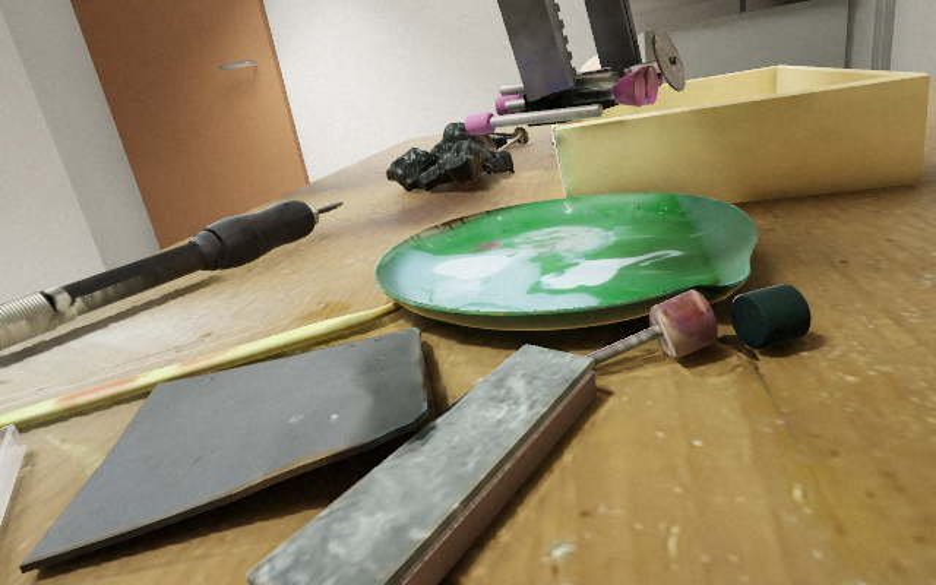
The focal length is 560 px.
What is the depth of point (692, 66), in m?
1.025
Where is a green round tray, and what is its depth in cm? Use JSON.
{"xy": [635, 255], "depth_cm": 18.9}
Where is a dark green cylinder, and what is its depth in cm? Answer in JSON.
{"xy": [786, 306], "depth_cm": 11.8}
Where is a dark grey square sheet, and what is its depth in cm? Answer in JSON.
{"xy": [217, 433], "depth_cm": 11.6}
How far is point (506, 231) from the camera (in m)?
0.243
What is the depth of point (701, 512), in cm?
8.4
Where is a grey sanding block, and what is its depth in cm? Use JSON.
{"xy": [383, 528], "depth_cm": 8.0}
